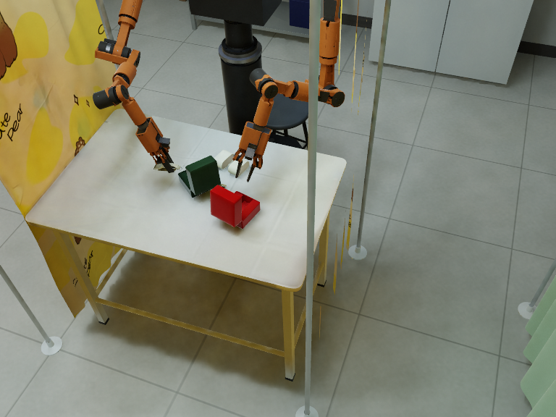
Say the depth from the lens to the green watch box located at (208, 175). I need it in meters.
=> Estimated at 1.88 m.
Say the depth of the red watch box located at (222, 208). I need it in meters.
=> Estimated at 1.78 m.
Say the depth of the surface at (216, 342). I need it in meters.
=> Estimated at 2.40 m.
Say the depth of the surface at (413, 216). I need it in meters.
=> Estimated at 2.85 m.
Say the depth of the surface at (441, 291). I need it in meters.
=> Estimated at 2.54 m.
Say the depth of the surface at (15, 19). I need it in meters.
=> Estimated at 1.71 m.
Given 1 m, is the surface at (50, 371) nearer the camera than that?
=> nope
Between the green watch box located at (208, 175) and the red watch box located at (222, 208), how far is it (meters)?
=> It's about 0.16 m.
